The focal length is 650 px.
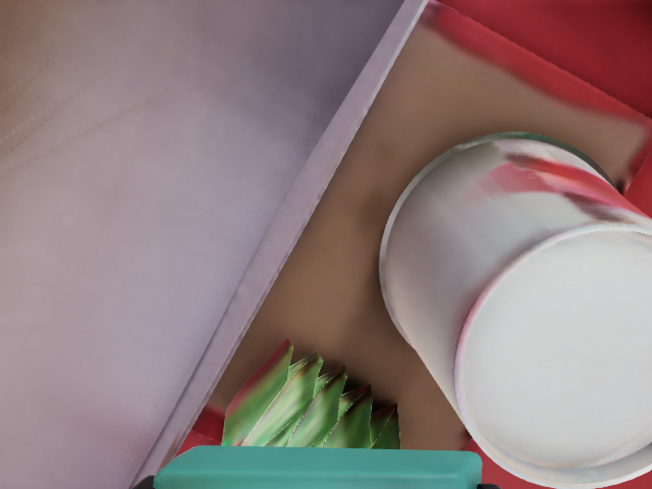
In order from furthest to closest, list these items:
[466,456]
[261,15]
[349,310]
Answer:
[349,310], [261,15], [466,456]

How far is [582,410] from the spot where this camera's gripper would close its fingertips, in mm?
59

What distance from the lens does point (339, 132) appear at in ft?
0.394

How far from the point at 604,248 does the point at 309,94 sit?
9.9cm

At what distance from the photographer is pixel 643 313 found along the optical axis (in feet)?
0.409

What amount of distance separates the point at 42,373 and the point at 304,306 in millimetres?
88

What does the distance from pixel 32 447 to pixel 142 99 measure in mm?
123

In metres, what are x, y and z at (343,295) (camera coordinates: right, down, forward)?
(0.006, 0.016, 0.205)

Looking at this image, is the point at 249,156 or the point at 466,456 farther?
the point at 249,156

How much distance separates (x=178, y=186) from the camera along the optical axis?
0.196m

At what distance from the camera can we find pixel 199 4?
183mm

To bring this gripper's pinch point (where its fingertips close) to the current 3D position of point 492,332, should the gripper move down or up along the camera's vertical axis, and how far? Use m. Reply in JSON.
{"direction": "up", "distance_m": 0.025}

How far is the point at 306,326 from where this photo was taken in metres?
0.207

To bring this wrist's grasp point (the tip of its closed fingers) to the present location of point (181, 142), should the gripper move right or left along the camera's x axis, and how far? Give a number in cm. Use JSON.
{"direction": "left", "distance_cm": 4.2}

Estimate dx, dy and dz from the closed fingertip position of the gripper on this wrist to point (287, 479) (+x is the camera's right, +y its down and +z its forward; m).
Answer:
(-0.005, -0.008, -0.009)

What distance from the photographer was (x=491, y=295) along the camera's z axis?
12.3 cm

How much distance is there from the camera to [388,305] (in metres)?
0.202

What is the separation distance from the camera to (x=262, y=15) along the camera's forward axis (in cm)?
18.4

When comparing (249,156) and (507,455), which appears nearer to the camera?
(507,455)

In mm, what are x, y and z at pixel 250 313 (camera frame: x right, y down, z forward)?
(-13, 12, 116)

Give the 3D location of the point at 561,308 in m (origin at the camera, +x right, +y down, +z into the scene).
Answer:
(0.045, 0.012, 0.124)

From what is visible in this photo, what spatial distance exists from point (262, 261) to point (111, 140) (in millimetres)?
80

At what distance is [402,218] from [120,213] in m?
0.085

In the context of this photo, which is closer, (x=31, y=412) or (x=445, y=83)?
(x=445, y=83)

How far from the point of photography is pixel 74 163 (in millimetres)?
195

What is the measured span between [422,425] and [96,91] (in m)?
0.145

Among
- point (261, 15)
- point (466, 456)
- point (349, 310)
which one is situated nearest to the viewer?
point (466, 456)
